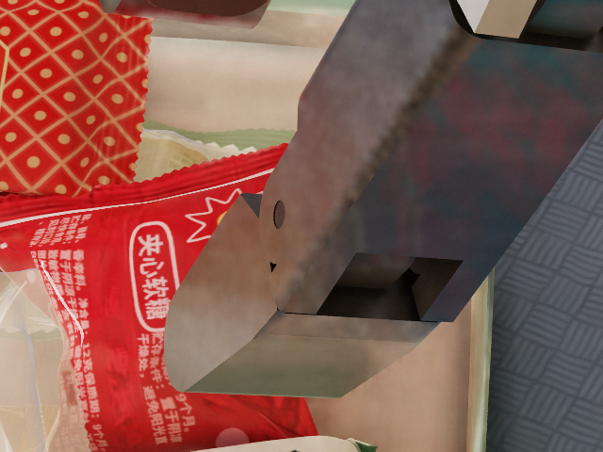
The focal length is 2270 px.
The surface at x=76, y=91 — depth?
0.543 m
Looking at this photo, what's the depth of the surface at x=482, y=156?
0.367 m
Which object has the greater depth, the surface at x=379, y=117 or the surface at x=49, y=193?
The surface at x=49, y=193
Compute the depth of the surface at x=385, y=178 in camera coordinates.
0.367 m
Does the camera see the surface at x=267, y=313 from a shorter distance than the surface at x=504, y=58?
No
